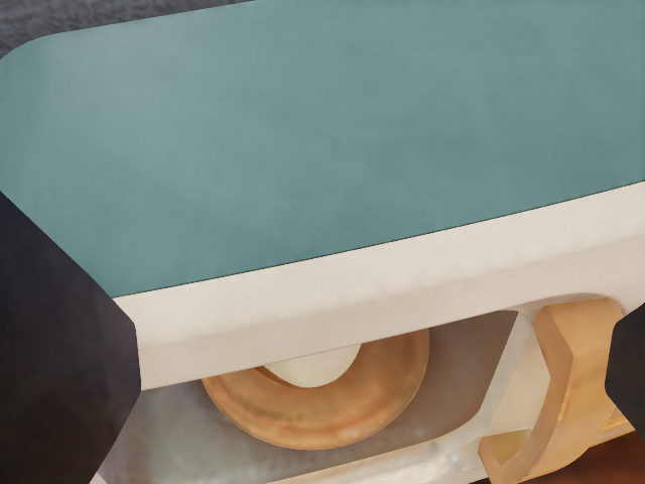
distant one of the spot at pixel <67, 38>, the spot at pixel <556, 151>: spot at pixel <67, 38>
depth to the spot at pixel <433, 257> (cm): 12
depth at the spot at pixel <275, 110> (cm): 15
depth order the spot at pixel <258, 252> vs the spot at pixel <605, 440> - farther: spot at pixel <605, 440>
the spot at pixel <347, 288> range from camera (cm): 11
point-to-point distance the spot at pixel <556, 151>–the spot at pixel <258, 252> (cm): 7
